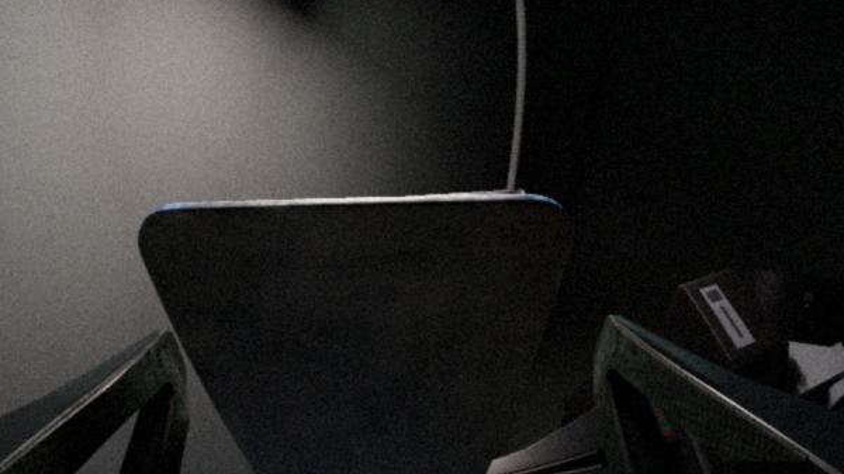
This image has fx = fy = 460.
Suppose you drive the end effector forward by 2in. Would you still come up short of the spot at (560, 438)? Format: JSON
=> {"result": false}
Using the camera on my hand, how far up or down is the spot at (560, 438) from where I point? Report lengths in inches. Format: JSON Use signs: + is up.
=> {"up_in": -2.8}
I'm aiming for the spot at (560, 438): left or right from here? Format: JSON
=> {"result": "right"}
